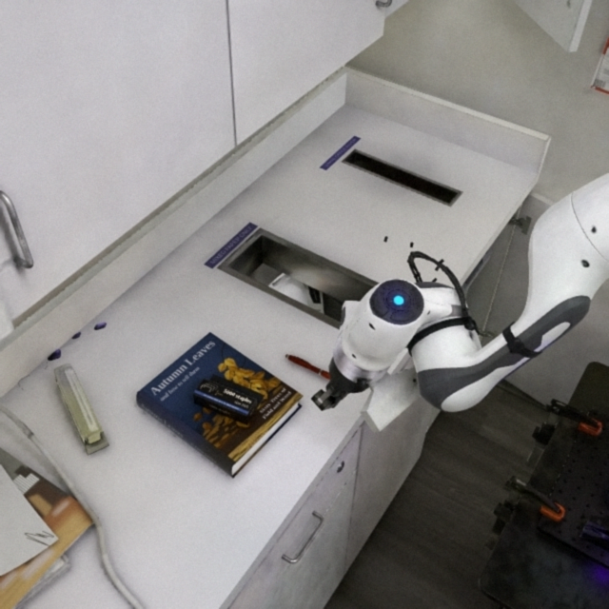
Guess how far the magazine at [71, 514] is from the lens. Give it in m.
1.20 meters
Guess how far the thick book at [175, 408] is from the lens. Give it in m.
1.31 meters
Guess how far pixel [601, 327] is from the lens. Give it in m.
1.98 meters
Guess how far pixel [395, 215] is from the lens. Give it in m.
1.76 meters
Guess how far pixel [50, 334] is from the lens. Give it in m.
1.42 meters
